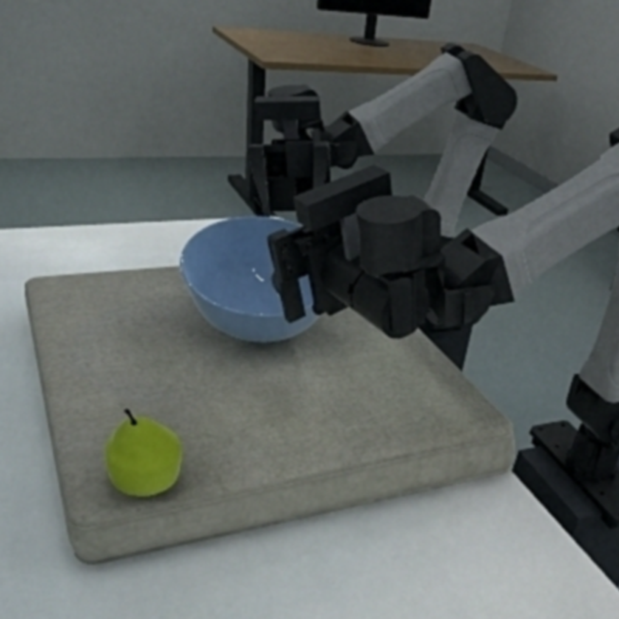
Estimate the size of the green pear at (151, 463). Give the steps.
Physical size ≈ 7.1 cm
Edge pixels: (107, 441), (177, 476)
Apparent size = sqrt((177 - 107)^2 + (476 - 441)^2) = 78 px
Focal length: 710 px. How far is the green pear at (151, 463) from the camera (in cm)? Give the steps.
Depth = focal length * physical size / apparent size = 710 * 7.1 / 78 = 64.6 cm
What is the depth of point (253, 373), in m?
0.857
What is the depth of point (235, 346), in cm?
90.0
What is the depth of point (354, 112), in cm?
110.1
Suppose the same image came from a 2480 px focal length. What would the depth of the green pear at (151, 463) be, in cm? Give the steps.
Depth = focal length * physical size / apparent size = 2480 * 7.1 / 78 = 225.7 cm
